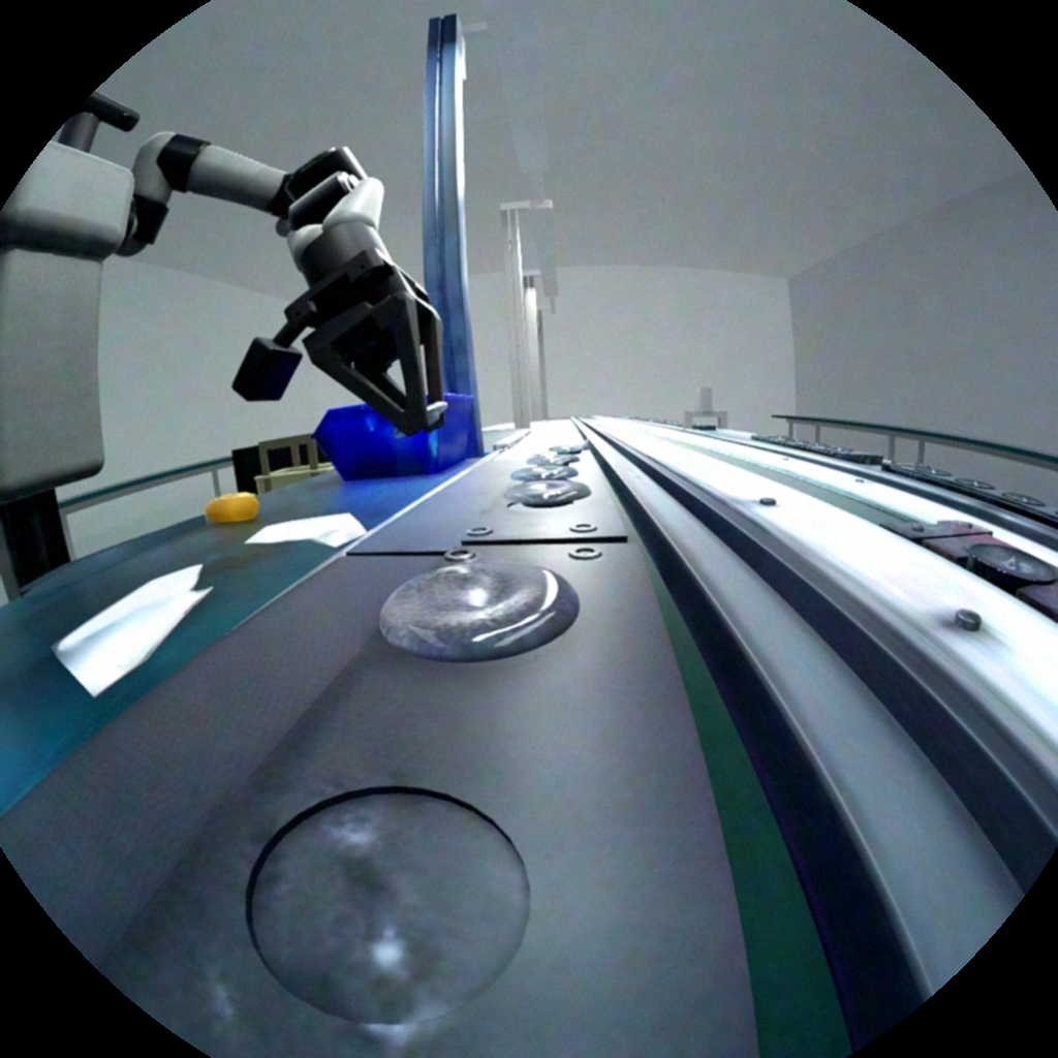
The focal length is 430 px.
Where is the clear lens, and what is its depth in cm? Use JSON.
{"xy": [486, 615], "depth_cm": 6.9}
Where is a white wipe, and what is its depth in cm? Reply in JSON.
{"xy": [348, 529], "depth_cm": 22.3}
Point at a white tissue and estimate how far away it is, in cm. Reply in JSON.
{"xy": [84, 649], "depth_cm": 8.4}
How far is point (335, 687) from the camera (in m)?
0.061
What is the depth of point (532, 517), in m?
0.162
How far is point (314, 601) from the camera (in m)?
0.102
